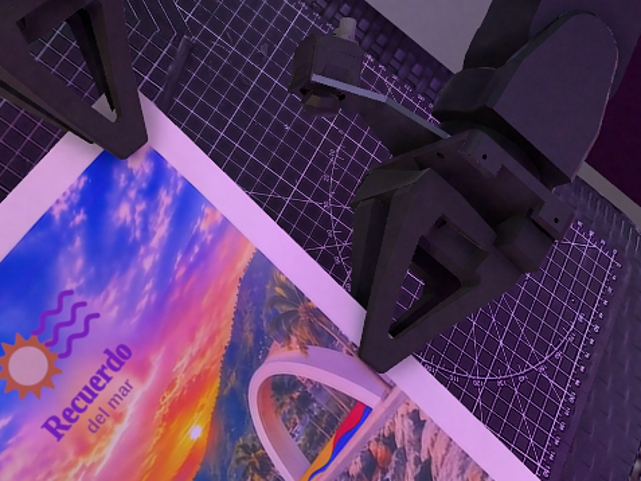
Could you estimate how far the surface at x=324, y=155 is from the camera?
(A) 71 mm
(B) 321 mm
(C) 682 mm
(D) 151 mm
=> (C) 682 mm
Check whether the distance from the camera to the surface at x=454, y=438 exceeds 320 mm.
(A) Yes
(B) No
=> (A) Yes
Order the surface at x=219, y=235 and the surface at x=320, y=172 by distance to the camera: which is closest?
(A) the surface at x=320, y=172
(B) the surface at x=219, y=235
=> (B) the surface at x=219, y=235
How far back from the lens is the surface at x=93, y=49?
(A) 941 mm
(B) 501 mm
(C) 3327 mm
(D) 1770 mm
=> (B) 501 mm
